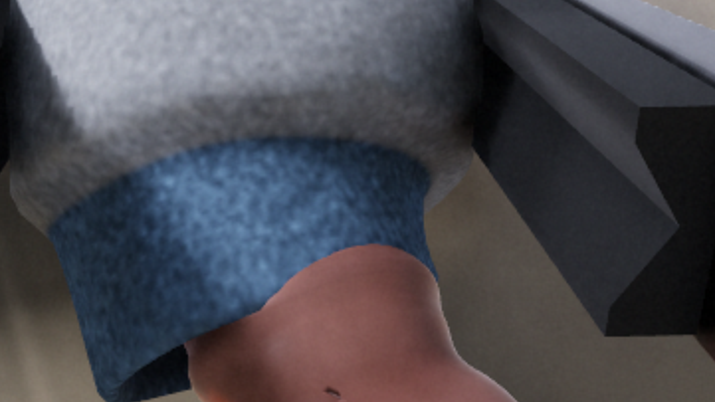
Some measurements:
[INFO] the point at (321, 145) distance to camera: 9.5 centimetres
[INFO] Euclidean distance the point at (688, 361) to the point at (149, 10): 13.0 centimetres
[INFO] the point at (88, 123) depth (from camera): 8.8 centimetres
